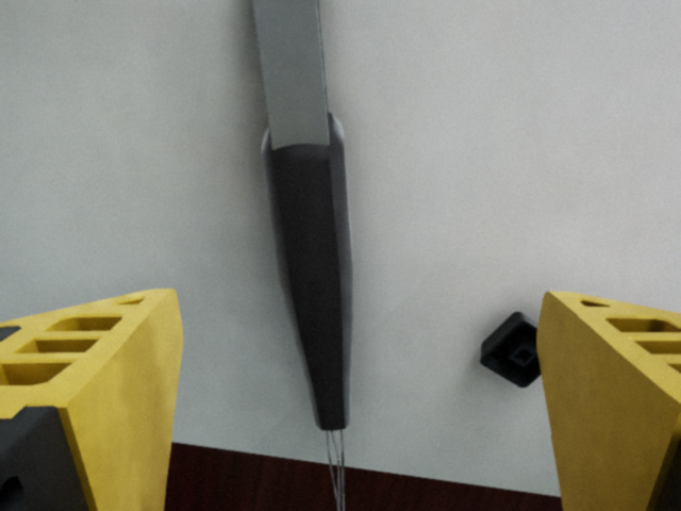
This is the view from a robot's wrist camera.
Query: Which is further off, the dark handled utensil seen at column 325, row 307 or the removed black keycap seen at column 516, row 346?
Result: The removed black keycap
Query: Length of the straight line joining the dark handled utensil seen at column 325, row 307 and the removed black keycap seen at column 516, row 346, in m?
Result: 0.062m
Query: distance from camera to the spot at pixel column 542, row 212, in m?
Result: 0.179m
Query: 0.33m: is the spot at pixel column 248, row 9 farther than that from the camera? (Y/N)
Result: N
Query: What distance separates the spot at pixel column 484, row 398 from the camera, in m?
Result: 0.212m
